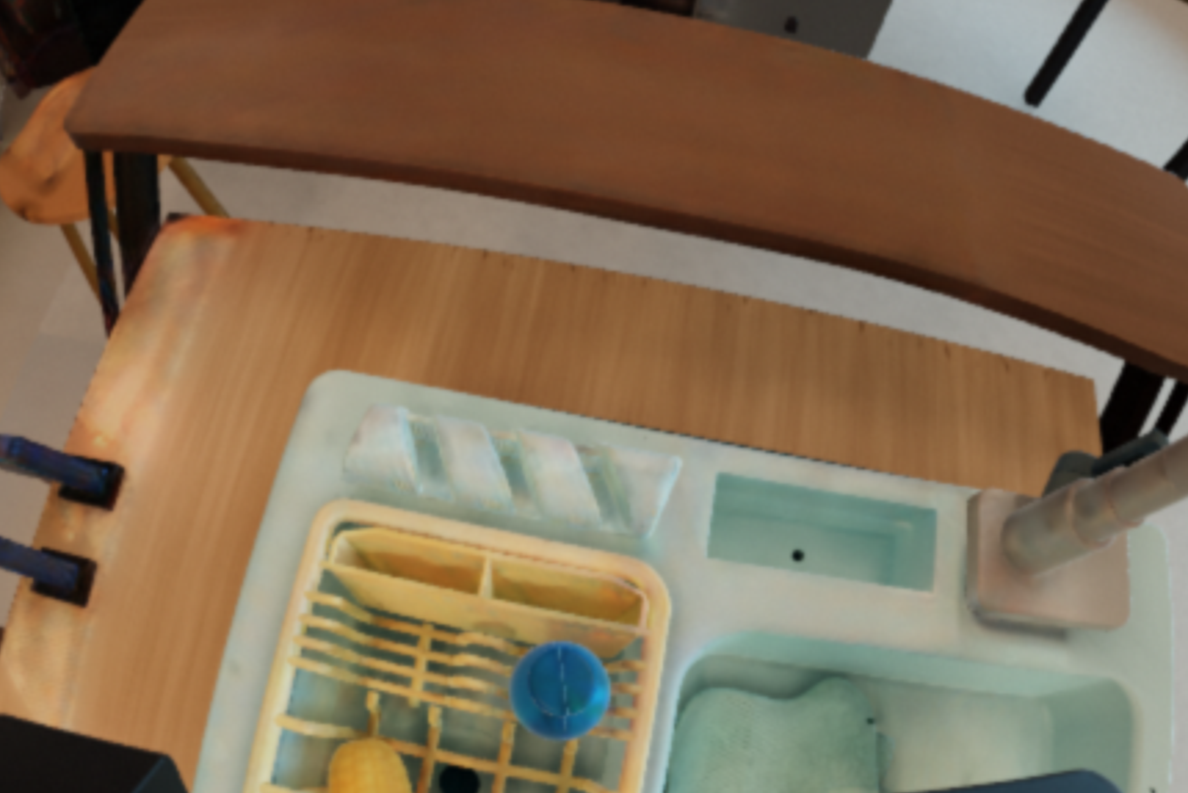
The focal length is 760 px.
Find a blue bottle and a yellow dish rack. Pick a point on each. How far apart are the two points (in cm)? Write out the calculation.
Blue bottle: pixel (570, 672), depth ≈ 18.4 cm
Yellow dish rack: pixel (495, 567), depth ≈ 26.5 cm
Offset in the image plane ≈ 3.0 cm
Depth offset = 26.5 - 18.4 = 8.1 cm
Straight-line distance = √(offset in the image plane² + depth offset²) = √(3.0² + 8.1²) = 8.6 cm
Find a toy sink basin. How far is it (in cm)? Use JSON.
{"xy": [949, 683], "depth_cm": 30.1}
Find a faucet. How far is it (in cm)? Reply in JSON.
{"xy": [1062, 598], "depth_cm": 25.9}
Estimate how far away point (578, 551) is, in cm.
26.1
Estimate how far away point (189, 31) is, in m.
0.351
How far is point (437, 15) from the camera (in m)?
0.356
